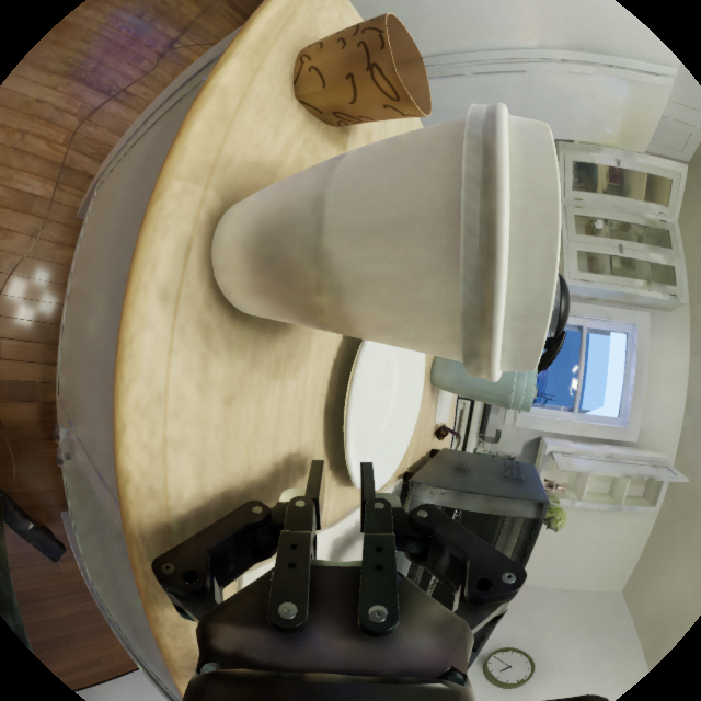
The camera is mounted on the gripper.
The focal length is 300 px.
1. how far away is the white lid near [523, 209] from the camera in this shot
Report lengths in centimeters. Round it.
About 4 cm.
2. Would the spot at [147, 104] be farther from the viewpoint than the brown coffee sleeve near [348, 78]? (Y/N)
Y.
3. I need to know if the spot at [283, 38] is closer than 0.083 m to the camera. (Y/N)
N.
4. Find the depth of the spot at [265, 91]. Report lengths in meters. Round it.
About 0.11 m.
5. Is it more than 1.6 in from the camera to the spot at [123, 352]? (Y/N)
Y.
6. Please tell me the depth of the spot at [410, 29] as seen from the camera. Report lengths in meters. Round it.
About 0.58 m.
